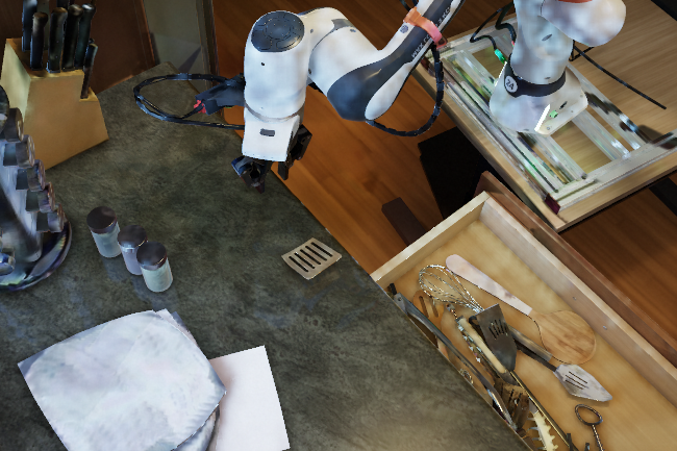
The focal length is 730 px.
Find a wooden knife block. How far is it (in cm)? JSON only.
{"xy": [30, 71], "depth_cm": 115.1}
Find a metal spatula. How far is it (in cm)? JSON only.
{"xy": [508, 346], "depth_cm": 130.6}
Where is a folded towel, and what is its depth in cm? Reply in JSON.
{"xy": [158, 383], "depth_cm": 105.3}
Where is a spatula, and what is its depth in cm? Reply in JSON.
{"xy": [569, 334], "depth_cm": 134.3}
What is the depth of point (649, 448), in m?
1.229
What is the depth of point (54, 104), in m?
1.205
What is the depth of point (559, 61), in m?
1.438
